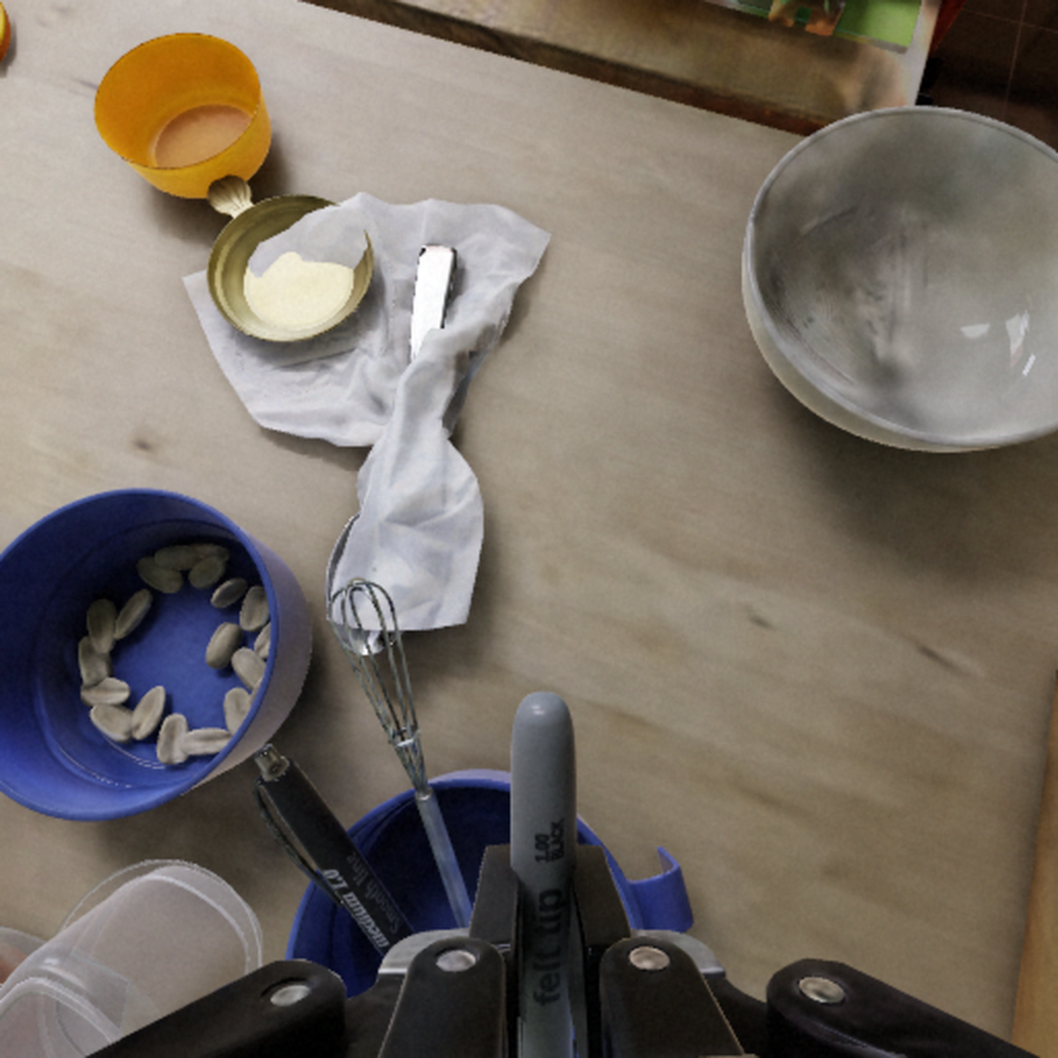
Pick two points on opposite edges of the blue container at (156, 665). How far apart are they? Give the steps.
Real size ≈ 10.5 cm
Endpoints: (156, 490), (156, 807)
Apparent size = 807 - 490 = 317 px
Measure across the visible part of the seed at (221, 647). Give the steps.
Real size ≈ 1.8 cm
Endpoints: (212, 667), (234, 624)
Apparent size = √((234 - 212)² + (667 - 624)²) = 48 px
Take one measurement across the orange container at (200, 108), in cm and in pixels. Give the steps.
Real size ≈ 7.6 cm
Endpoints: (109, 147), (260, 83)
Apparent size = √((260 - 109)² + (147 - 83)²) = 164 px
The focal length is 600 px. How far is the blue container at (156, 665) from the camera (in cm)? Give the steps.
Distance from the camera = focal length × real size / apparent size = 600 × 10.5 / 317 = 19.9 cm
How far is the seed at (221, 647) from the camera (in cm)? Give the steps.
Distance from the camera = focal length × real size / apparent size = 600 × 1.8 / 48 = 22.5 cm
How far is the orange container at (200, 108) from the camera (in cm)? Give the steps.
Distance from the camera = focal length × real size / apparent size = 600 × 7.6 / 164 = 27.8 cm
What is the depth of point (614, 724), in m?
0.237
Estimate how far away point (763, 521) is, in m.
0.254
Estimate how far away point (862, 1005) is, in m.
0.064
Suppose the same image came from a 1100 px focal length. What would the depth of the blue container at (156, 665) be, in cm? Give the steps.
Distance from the camera = focal length × real size / apparent size = 1100 × 10.5 / 317 = 36.4 cm
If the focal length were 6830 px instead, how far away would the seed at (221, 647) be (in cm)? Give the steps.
Distance from the camera = focal length × real size / apparent size = 6830 × 1.8 / 48 = 256.1 cm
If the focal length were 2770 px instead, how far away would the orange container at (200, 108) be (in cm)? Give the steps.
Distance from the camera = focal length × real size / apparent size = 2770 × 7.6 / 164 = 128.4 cm
